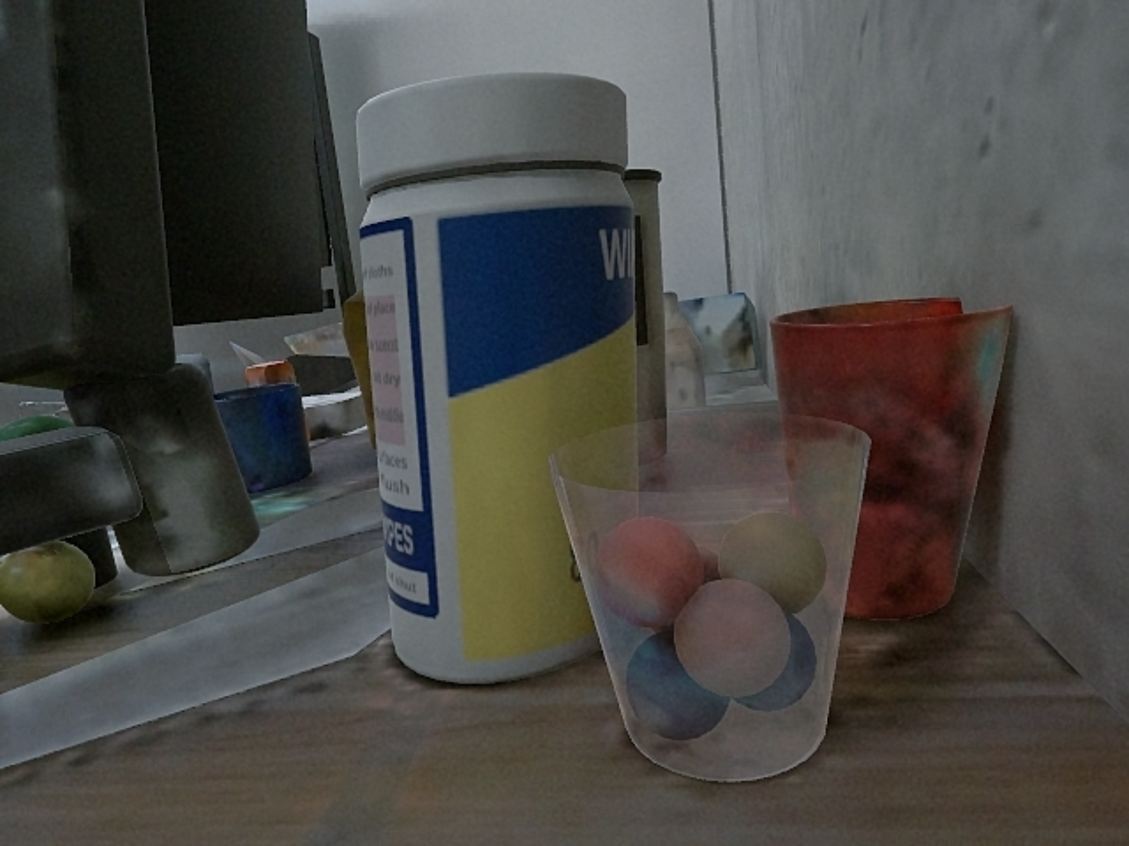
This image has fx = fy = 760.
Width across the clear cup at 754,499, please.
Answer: The clear cup at 754,499 is roughly 6.9 centimetres across.
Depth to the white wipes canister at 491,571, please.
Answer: The white wipes canister at 491,571 lies at roughly 26.5 centimetres from the camera.
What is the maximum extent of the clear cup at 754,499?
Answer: The longest measurement of the clear cup at 754,499 is around 11.5 centimetres.
